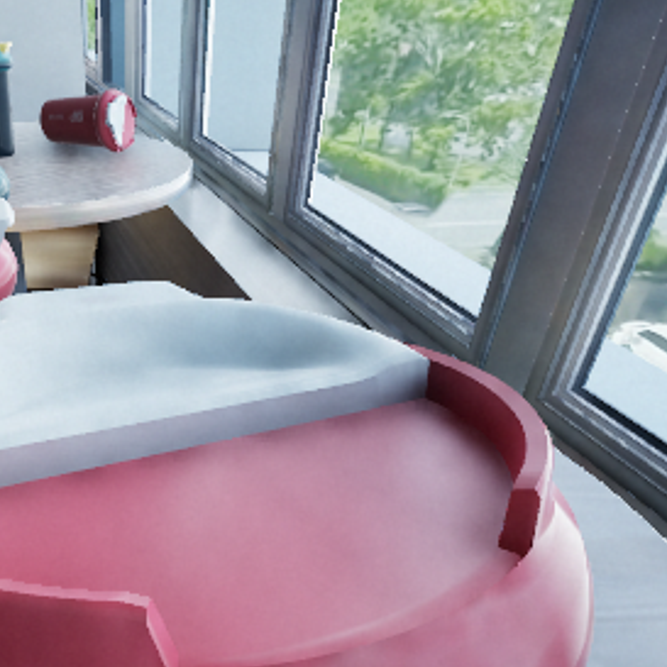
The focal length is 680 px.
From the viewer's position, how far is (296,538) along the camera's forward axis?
5.8cm

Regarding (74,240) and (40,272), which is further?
(74,240)

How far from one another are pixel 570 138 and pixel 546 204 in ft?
0.163

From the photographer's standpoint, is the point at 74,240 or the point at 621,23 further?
the point at 74,240

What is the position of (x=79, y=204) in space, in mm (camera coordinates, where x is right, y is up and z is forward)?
(-306, 153, 805)

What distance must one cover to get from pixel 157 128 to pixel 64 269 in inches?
18.88

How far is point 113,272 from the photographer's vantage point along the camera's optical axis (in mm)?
1823

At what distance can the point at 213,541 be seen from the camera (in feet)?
0.187

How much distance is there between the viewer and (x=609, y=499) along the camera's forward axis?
1.269ft

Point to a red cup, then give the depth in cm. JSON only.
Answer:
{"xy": [106, 511], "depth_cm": 6.1}

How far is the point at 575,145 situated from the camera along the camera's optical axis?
0.573 metres

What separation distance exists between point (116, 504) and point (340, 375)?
0.035m

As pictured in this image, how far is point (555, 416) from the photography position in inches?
22.77

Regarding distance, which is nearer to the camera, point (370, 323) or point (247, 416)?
point (247, 416)

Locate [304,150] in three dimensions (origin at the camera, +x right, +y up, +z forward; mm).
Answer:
(-48, 247, 995)

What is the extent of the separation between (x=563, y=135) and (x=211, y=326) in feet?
1.764

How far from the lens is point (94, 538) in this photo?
0.184 feet

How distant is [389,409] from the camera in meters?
0.091
